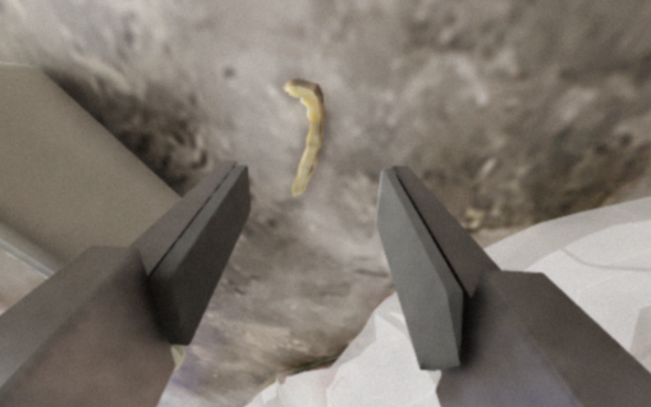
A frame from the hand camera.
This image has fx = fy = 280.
Q1. From the camera, how far is the curved yellow-brown scrap at pixel (x=303, y=88) in inches?
A1. 4 in

Q2. Am I right that pixel (x=504, y=378) is closer to the camera than pixel (x=4, y=74), or not?
A2. Yes

Q3. How far away does pixel (x=65, y=243) sit from the point where this was shot in inches?
A3. 3 in

Q4. I want to know how far the curved yellow-brown scrap at pixel (x=303, y=88) is from pixel (x=432, y=248). In inches, please.
A4. 3 in

Q5. How far is pixel (x=157, y=211) from where the picture was taken in inches?
A5. 5 in

Q6. How far is it from pixel (x=65, y=243) over to pixel (x=235, y=193) in inches?
A6. 2 in

Q7. Guess how far pixel (x=117, y=147) is from the lens. In inches, please.
A7. 4 in

